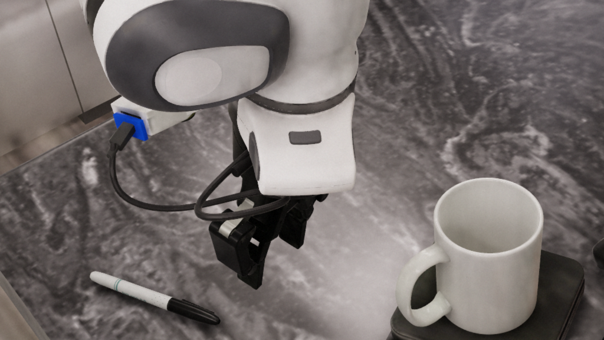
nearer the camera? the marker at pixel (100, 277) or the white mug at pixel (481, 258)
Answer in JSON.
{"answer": "white mug"}
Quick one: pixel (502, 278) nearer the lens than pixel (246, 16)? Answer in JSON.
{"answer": false}
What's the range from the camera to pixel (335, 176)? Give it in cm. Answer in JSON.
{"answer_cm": 68.9}
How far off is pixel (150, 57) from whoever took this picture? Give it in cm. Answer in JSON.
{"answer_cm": 60.9}
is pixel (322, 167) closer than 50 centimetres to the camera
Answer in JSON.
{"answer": false}
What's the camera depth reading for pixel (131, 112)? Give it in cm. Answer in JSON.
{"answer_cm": 74.1}
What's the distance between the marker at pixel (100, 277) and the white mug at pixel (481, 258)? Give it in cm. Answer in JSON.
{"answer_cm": 35.9}
